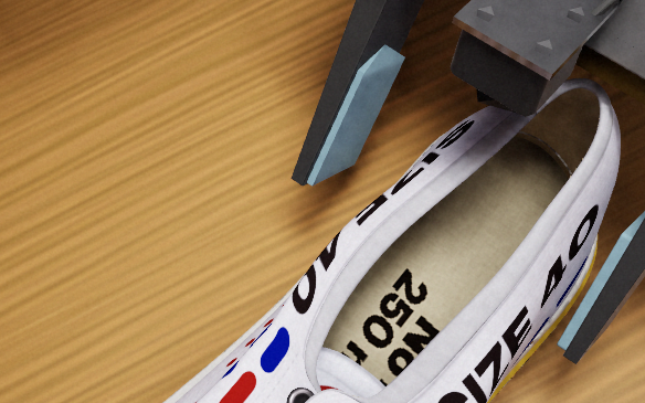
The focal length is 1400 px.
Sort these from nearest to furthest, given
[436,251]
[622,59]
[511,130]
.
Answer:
[622,59]
[511,130]
[436,251]

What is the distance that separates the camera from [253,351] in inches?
14.58

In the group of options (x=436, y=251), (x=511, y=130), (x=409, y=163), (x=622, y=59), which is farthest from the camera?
(x=409, y=163)

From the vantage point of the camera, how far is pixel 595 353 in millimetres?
414

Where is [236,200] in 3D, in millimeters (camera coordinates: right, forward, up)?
(-27, 441, 0)

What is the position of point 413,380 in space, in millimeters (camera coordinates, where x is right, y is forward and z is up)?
(23, 356, -46)

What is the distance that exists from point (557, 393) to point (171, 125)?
15.0 centimetres

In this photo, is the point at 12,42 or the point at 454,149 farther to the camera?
the point at 12,42

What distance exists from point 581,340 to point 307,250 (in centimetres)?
9.8

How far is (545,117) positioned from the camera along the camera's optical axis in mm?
401

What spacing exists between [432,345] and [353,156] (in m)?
0.084

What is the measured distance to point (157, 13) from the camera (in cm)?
47.0

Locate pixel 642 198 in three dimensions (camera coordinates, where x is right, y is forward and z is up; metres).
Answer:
(0.099, 0.432, 0.001)

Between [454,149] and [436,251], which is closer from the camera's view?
[454,149]

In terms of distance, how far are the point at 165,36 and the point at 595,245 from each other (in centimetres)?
16.1

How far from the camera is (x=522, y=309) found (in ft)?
1.180

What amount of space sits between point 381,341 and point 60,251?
110 mm

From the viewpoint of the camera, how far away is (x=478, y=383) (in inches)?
13.98

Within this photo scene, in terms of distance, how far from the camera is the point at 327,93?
1.280ft

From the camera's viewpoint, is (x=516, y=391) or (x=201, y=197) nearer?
(x=516, y=391)

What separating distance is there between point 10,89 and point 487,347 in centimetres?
19.5

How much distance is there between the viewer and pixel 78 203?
44.5 centimetres

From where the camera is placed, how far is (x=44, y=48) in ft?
1.536
